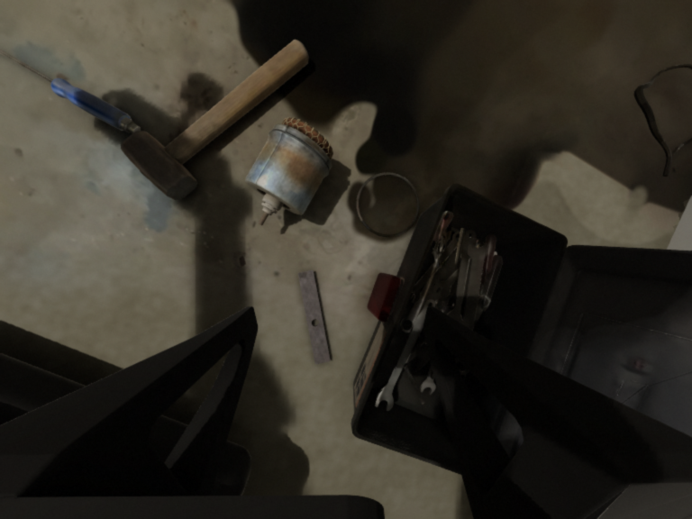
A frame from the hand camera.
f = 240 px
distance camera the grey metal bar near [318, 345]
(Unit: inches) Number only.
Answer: 14.6
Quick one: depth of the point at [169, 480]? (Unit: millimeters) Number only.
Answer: 62
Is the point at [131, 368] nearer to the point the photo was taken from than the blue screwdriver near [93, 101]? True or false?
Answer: true
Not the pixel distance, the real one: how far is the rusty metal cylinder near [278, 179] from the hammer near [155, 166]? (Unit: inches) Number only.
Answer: 7.1
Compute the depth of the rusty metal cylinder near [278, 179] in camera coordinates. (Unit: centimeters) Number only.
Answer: 29.2
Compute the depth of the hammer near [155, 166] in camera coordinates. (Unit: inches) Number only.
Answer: 12.7
